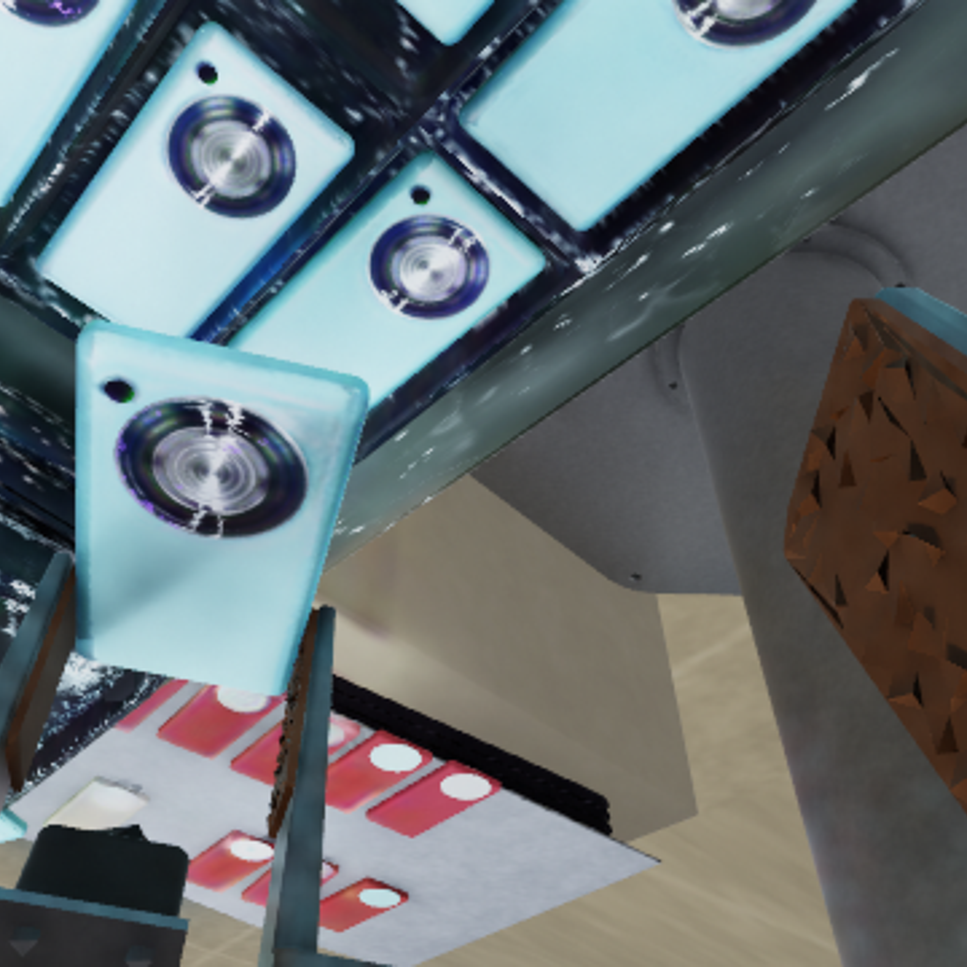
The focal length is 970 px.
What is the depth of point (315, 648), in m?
0.225
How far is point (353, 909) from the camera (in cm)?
101.9
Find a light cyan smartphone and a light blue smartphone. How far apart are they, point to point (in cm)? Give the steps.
Light cyan smartphone: pixel (186, 519), depth ≈ 20.6 cm
Light blue smartphone: pixel (197, 146), depth ≈ 28.8 cm
Offset across the image ≈ 10.9 cm
Depth offset = 28.8 - 20.6 = 8.2 cm
Distance = √(offset across the image² + depth offset²) = √(10.9² + 8.2²) = 13.6 cm
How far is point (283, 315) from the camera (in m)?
0.327
